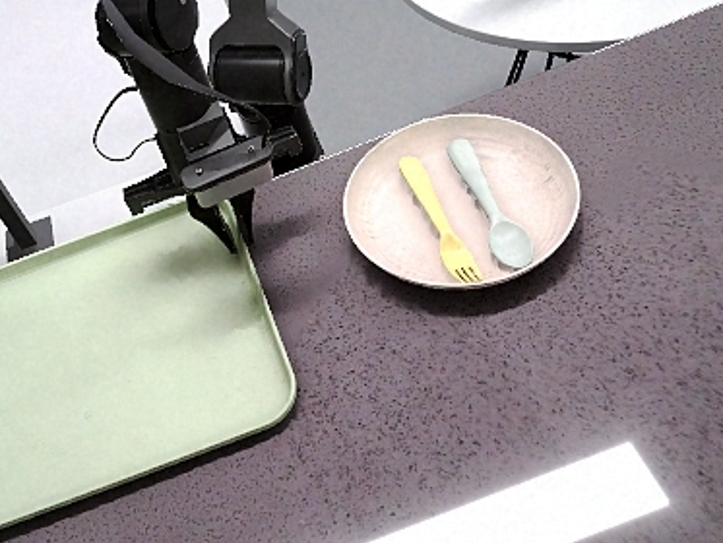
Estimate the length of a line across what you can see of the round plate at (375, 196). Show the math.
Physical span ≈ 19.7 cm
Edges: (343, 201), (579, 201)
Span in the image = 579 - 343 = 236 px
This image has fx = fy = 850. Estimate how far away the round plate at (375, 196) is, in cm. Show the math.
Distance from the camera = focal length * physical span / span in the image = 850 * 19.7 / 236 = 71.0 cm
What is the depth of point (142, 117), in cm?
111.6
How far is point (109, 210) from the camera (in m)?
1.013
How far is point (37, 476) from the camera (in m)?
0.681
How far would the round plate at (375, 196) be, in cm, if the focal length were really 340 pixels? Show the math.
Distance from the camera = focal length * physical span / span in the image = 340 * 19.7 / 236 = 28.4 cm
